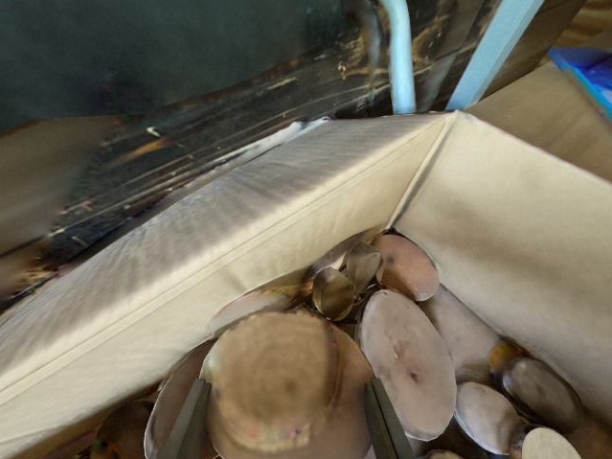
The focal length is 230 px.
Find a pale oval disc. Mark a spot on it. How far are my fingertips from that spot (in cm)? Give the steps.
Where the fingertips would meet: pixel (287, 392), depth ≈ 10.4 cm
Pale oval disc: pixel (475, 415), depth ≈ 16.3 cm
Ahead = object depth - fingertip depth = 16.3 - 10.4 = 5.9 cm
Right of the fingertips ≈ 13.1 cm
Down from the fingertips ≈ 5.8 cm
Total distance = sqrt(ahead^2 + right^2 + down^2) = sqrt(5.9^2 + 13.1^2 + 5.8^2) = 15.5 cm
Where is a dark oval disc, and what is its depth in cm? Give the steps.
Pixel: (532, 378)
Edge pixels: (526, 412), (562, 377)
Apparent span = sqrt((562 - 526)^2 + (412 - 377)^2) = 50 px
Physical span ≈ 3.6 cm
Distance from the camera = focal length * physical span / apparent span = 230 * 3.6 / 50 = 16.6 cm
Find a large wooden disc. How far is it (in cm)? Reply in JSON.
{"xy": [264, 421], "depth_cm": 9.7}
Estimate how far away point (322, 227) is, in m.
0.13
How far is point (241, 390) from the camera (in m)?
0.10
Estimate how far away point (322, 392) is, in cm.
10.5
